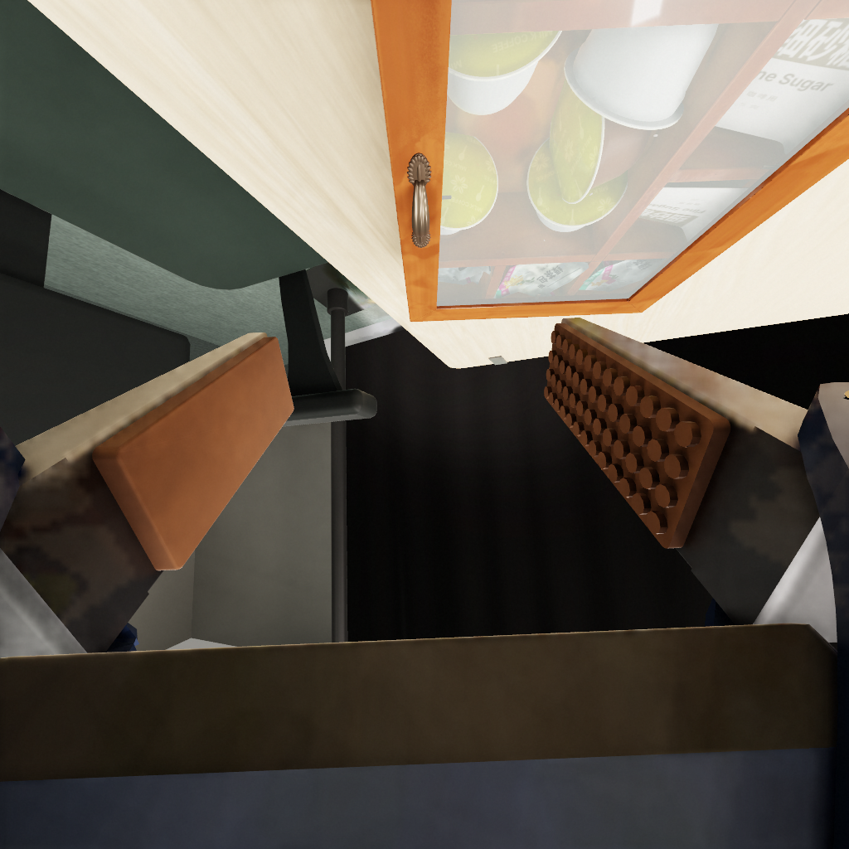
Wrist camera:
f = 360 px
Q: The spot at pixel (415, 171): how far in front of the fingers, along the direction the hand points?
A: about 8.3cm
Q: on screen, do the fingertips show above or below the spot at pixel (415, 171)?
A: below
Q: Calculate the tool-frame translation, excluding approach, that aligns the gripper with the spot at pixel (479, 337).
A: right 8.7cm / down 9.6cm
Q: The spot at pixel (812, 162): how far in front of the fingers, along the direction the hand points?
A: about 8.7cm
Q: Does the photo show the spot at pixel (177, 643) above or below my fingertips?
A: below
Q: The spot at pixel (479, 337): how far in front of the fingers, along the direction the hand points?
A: about 40.3cm
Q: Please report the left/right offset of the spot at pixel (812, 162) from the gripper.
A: right 16.9cm
